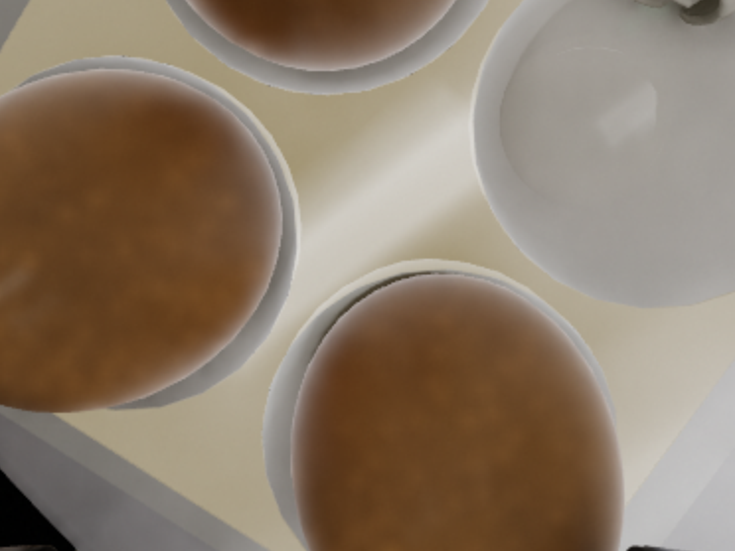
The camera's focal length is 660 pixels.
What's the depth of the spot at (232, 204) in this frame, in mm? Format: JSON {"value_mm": 74}
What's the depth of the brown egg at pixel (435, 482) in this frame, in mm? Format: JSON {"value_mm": 65}
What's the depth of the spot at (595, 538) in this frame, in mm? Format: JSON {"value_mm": 68}
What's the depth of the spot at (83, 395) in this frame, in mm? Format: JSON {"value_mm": 68}
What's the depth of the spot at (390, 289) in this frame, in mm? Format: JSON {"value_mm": 93}
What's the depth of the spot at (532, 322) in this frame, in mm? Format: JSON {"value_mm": 83}
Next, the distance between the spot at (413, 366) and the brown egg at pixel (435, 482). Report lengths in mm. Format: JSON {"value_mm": 13}
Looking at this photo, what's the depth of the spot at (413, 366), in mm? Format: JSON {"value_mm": 74}
